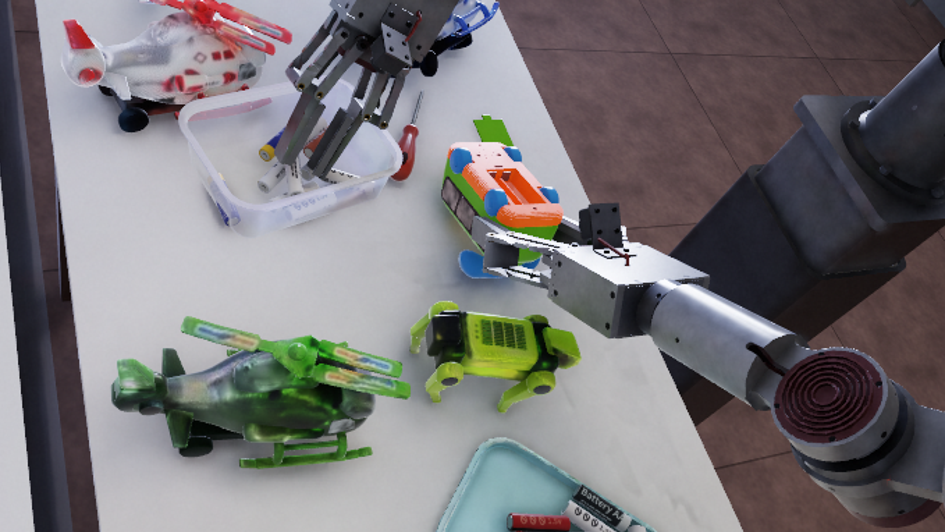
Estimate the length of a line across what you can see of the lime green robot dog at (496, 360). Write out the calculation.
Physical size: about 12.6 cm
Opposite edges: (409, 347), (556, 369)
Size in pixels = sqrt((556 - 409)^2 + (369 - 347)^2) = 149 px
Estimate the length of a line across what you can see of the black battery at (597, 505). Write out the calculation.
Physical size: about 5.1 cm
Opposite edges: (575, 490), (628, 526)
Size in pixels = sqrt((628 - 575)^2 + (526 - 490)^2) = 64 px
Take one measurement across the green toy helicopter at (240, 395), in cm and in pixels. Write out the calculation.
Physical size: about 17.7 cm
Opposite edges: (117, 376), (369, 415)
Size in pixels = sqrt((369 - 117)^2 + (415 - 376)^2) = 255 px
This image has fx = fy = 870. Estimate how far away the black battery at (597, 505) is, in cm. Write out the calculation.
Distance from the camera = focal length * physical size / size in pixels = 870 * 5.1 / 64 = 69.3 cm
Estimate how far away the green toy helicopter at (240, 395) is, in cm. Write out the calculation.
Distance from the camera = focal length * physical size / size in pixels = 870 * 17.7 / 255 = 60.4 cm
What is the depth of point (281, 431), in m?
0.598
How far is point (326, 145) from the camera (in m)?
0.771
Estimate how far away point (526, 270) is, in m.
0.698
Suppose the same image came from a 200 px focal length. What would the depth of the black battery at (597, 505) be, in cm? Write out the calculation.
Distance from the camera = focal length * physical size / size in pixels = 200 * 5.1 / 64 = 15.9 cm
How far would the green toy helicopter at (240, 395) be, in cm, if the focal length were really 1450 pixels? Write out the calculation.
Distance from the camera = focal length * physical size / size in pixels = 1450 * 17.7 / 255 = 100.6 cm
